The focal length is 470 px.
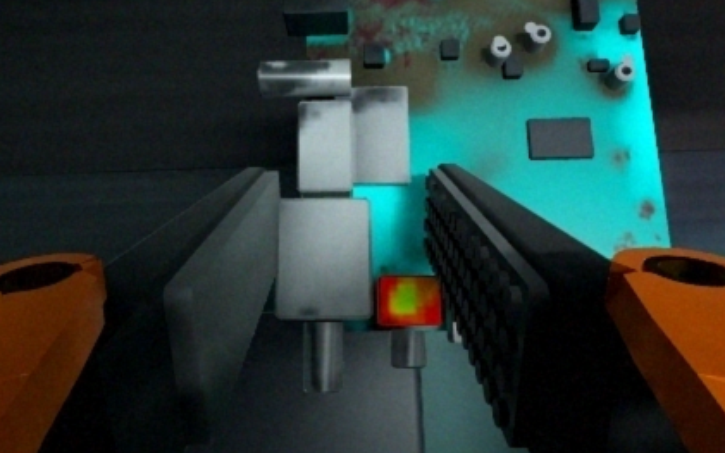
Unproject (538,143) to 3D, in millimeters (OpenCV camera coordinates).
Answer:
(44, -21, 122)

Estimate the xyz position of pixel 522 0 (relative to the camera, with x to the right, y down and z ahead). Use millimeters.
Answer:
(43, -61, 132)

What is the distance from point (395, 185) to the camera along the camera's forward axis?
119 millimetres

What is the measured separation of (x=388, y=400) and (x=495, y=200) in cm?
12.7

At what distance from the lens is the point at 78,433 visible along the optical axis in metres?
0.04

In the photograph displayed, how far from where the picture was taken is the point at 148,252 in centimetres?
5.5

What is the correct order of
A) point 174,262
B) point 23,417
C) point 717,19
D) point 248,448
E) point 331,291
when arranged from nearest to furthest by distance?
point 23,417 → point 174,262 → point 331,291 → point 248,448 → point 717,19

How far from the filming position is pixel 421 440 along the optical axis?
0.588 ft

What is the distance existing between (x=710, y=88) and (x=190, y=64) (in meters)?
0.34

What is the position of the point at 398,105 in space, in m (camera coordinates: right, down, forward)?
(0.009, -0.031, 0.122)

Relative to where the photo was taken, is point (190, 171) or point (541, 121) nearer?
point (541, 121)

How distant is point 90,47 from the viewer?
1.036 ft

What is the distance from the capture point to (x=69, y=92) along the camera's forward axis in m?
0.31

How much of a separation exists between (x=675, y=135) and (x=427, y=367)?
21.2cm

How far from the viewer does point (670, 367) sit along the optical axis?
0.092 feet

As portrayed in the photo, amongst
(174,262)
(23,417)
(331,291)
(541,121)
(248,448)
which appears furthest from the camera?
(248,448)

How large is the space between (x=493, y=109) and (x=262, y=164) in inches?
7.93

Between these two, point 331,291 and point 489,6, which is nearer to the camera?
point 331,291

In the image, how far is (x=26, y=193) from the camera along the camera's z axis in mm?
287

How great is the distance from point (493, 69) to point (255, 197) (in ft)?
0.26

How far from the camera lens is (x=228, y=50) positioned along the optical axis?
317 mm

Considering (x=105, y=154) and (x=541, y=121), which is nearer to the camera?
(x=541, y=121)

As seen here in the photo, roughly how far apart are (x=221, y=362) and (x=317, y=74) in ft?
0.26
